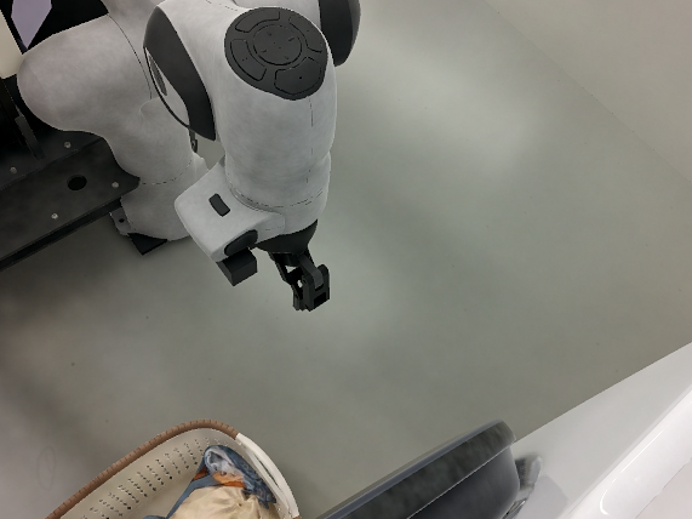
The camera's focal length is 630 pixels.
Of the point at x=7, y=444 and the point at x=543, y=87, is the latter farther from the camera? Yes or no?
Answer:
yes
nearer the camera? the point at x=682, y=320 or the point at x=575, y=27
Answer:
point at x=682, y=320
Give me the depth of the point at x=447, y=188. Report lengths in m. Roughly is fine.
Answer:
1.15
